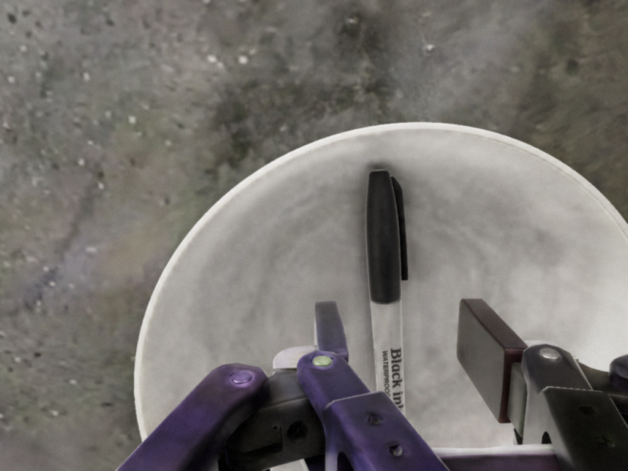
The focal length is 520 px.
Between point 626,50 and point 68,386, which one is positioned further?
point 68,386

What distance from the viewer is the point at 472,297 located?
22.9 cm

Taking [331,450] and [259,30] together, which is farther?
[259,30]

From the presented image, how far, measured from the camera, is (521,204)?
193 mm

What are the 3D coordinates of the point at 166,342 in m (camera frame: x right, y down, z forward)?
(-0.050, 0.036, 0.175)

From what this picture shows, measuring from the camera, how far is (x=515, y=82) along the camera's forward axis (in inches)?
8.29

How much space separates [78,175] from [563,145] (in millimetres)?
200

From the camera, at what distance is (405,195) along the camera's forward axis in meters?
0.211

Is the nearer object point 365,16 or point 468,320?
point 468,320

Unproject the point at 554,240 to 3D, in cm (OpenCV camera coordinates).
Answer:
(9.0, 0.2, 19.4)

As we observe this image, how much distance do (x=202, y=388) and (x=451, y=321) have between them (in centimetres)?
14.9

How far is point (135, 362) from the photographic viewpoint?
158 millimetres

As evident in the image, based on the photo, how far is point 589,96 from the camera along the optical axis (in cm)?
21.4

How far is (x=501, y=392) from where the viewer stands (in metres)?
0.135

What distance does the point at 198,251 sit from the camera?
0.552 ft

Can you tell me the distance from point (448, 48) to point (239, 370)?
0.154 metres

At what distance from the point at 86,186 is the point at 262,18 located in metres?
0.097
